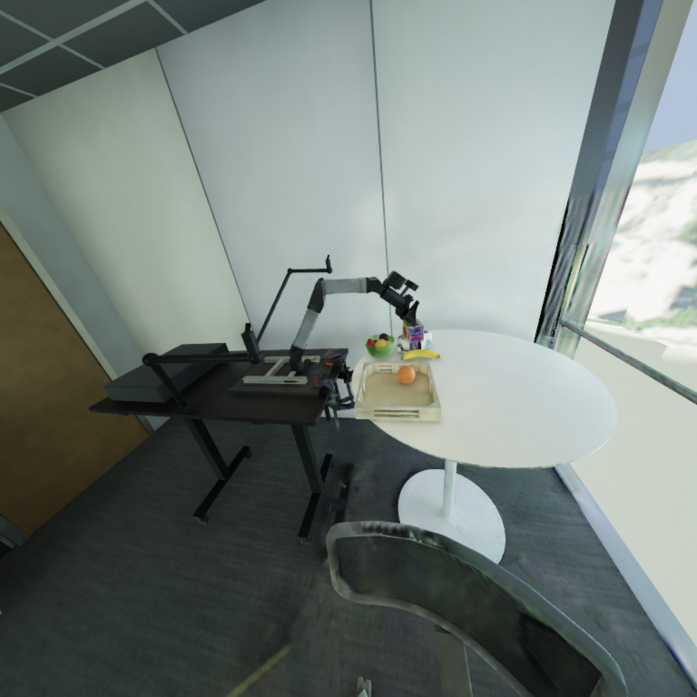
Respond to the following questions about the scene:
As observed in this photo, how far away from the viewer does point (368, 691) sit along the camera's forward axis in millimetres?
890

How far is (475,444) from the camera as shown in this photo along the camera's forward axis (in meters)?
0.66

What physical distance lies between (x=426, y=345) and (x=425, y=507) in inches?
43.01

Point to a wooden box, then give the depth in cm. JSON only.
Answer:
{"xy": [421, 403], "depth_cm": 82.8}

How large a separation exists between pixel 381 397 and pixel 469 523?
1.16 meters

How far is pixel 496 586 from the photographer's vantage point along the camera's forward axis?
0.42m

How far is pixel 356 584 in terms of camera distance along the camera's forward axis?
1.852 ft

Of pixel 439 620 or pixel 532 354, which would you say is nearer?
pixel 439 620

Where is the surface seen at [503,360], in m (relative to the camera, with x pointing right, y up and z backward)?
(0.678, -0.054, -1.008)

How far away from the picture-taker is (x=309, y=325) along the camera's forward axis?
3.362ft

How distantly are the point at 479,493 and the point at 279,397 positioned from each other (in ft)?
4.85

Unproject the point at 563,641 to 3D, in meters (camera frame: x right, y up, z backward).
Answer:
(0.338, -0.461, -0.362)

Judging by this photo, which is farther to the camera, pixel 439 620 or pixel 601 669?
pixel 439 620

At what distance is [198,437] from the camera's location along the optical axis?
5.080 ft

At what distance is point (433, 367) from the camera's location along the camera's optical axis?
1.04m

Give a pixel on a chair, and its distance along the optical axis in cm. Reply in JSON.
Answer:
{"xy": [390, 578], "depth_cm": 54.6}

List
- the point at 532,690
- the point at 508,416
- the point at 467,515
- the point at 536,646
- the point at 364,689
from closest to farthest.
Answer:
1. the point at 536,646
2. the point at 532,690
3. the point at 508,416
4. the point at 364,689
5. the point at 467,515

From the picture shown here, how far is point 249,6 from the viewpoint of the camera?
1.17m

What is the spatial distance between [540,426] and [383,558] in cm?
57.1
